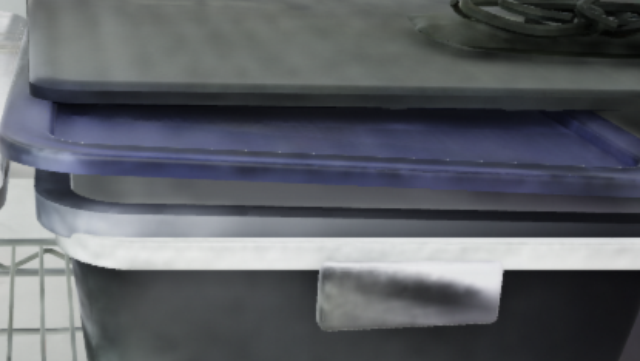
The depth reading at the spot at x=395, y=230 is 50.9 cm.
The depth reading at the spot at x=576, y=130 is 61.4 cm.
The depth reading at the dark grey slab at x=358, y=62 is 64.9 cm.
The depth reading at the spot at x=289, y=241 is 49.8 cm.
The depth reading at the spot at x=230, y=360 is 54.1 cm.
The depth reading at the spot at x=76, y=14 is 72.9 cm.
